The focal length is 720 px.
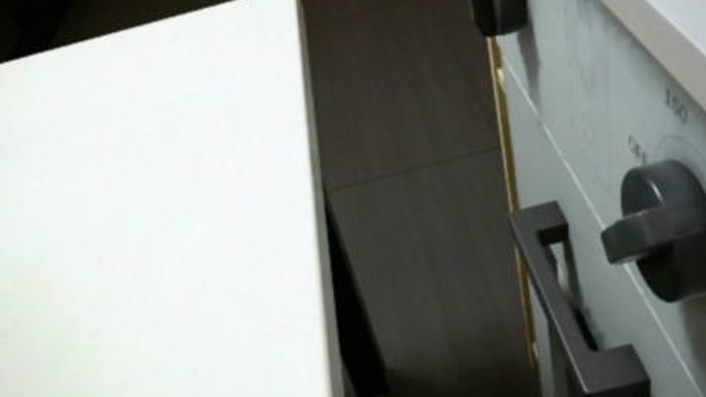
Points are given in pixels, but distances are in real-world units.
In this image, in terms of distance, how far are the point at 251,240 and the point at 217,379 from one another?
76 millimetres

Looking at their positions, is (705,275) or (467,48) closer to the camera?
(705,275)

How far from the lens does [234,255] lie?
1.048ft

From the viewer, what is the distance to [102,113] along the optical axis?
0.461 meters

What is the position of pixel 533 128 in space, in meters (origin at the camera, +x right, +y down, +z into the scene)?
(0.098, -0.038, 0.385)

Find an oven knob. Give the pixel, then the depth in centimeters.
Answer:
[683,268], 18.2 centimeters

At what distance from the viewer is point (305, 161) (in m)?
0.364

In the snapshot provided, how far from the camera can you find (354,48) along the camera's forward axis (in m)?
1.425

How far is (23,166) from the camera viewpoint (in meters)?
0.432

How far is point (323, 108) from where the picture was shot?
4.175 feet

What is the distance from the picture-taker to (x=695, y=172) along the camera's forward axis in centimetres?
18.8

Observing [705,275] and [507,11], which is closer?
[705,275]

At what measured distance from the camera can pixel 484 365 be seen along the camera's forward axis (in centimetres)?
76.9

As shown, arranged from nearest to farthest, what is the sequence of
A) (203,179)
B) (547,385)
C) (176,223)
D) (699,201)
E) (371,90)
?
(699,201) → (176,223) → (203,179) → (547,385) → (371,90)

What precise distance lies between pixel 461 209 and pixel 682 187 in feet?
2.605

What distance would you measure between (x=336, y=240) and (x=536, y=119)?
292 millimetres

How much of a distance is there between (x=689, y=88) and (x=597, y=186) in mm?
133

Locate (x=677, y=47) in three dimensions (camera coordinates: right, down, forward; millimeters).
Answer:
(72, -34, 158)
